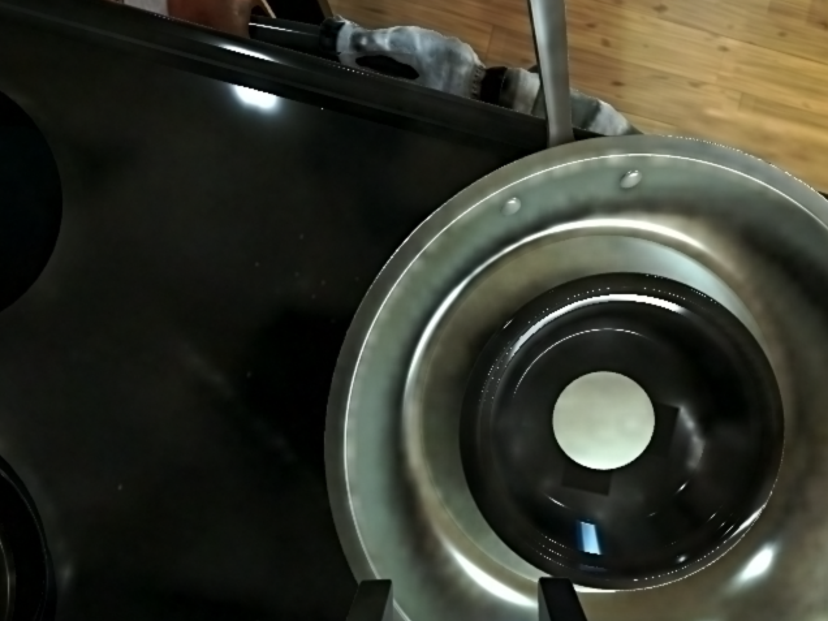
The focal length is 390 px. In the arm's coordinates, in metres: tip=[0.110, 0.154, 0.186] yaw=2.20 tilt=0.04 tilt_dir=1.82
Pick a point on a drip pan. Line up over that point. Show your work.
Drip pan: pixel (706, 486)
Spot straight below the gripper: (450, 412)
Offset right in the picture ≈ 0.153 m
Offset up in the picture ≈ -0.042 m
Picture right, in the arm's axes = (cos(yaw), sin(yaw)) = (cos(2.20), sin(2.20)) = (-0.589, 0.808)
Picture up, in the arm's axes = (-sin(yaw), cos(yaw)) = (-0.808, -0.589)
Move = offset right * picture right + offset up * picture up = 0.153 * (-0.589, 0.808) + (-0.042) * (-0.808, -0.589) = (-0.056, 0.148) m
Goal = tip + move = (0.110, 0.154) + (-0.056, 0.148) = (0.054, 0.302) m
Length of the move = sqrt((-0.056)^2 + 0.148^2) = 0.158 m
Lined up before moving (within 0.02 m)? 0.158 >= 0.02, so no
